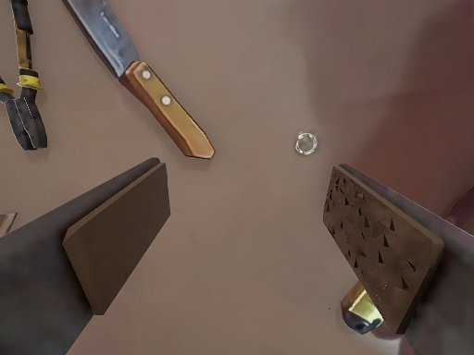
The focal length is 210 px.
Q: How should I move, left or right, to get my gripper in line with the kitchen knife at <167, 109>? Format: JSON
A: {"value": "left"}
Q: How should I move, left or right, to get my gripper in line with the surface at <347, 296>? Format: JSON
A: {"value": "right"}
Q: How should I move, left or right, to get my gripper in line with the pliers at <24, 123>? Format: JSON
A: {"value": "left"}
Q: How should I move, left or right, to get my gripper in line with the surface at <155, 101>? Format: JSON
A: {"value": "left"}
